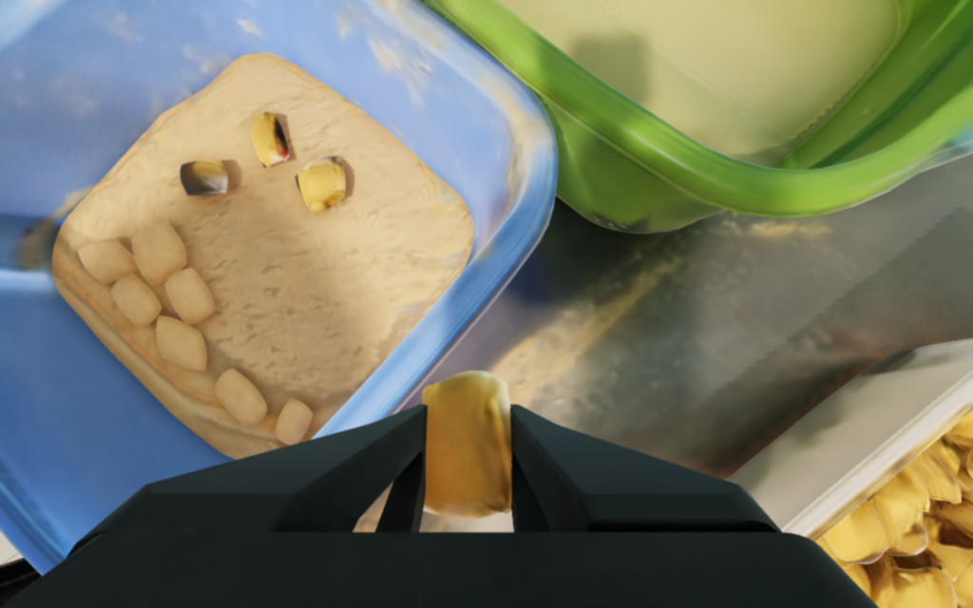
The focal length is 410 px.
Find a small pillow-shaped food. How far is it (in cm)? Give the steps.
Pixel: (204, 172)
Edges: (180, 179), (228, 176)
Span in pixels = sqrt((228 - 180)^2 + (179 - 176)^2) = 48 px
Real span: about 2.9 cm
Distance from the camera = focal length * real span / span in pixels = 410 * 2.9 / 48 = 24.8 cm
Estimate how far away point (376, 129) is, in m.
0.283
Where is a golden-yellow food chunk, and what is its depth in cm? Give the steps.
Pixel: (456, 453)
Edges: (466, 371), (467, 519)
Span in pixels = sqrt((467 - 466)^2 + (519 - 371)^2) = 148 px
Real span: about 3.7 cm
Distance from the camera = focal length * real span / span in pixels = 410 * 3.7 / 148 = 10.2 cm
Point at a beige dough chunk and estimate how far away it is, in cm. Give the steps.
Pixel: (235, 400)
Edges: (219, 376), (262, 419)
Span in pixels = sqrt((262 - 219)^2 + (419 - 376)^2) = 61 px
Real span: about 3.6 cm
Distance from the camera = focal length * real span / span in pixels = 410 * 3.6 / 61 = 24.2 cm
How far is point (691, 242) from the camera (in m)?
0.290
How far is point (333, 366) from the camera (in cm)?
25.3
